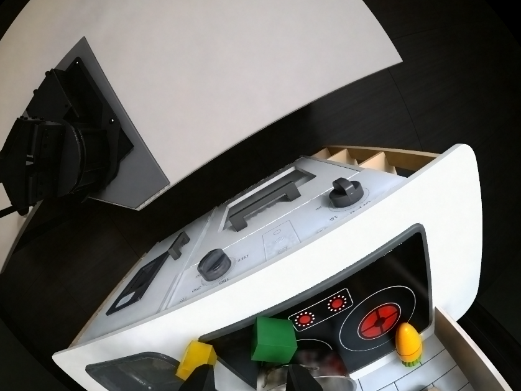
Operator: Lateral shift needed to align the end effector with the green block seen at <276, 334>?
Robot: Right 26 mm.
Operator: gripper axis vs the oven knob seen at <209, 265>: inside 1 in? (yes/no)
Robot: No.
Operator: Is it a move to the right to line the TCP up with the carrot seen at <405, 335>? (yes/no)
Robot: Yes.
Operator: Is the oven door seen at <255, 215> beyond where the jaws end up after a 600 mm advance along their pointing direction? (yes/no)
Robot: No.
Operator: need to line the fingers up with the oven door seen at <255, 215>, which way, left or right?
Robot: Right.
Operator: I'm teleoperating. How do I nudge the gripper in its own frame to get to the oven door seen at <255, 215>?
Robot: Right 15 mm / up 130 mm / forward 252 mm.
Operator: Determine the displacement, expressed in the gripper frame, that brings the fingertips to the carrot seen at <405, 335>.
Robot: Right 189 mm / down 24 mm / forward 64 mm.
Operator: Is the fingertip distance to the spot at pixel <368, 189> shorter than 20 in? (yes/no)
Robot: Yes.
